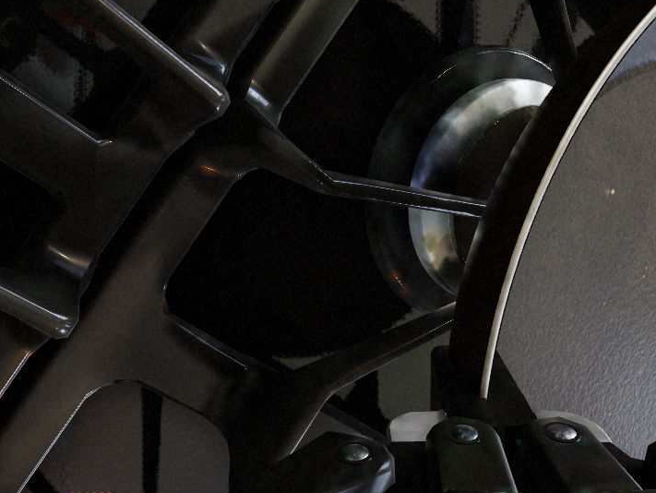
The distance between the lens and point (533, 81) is 0.268 m.
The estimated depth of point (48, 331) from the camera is 0.170 m.
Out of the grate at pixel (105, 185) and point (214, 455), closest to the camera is the grate at pixel (105, 185).
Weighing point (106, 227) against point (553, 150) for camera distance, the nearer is point (553, 150).
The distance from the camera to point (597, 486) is 0.104 m.
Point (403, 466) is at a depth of 0.120 m.
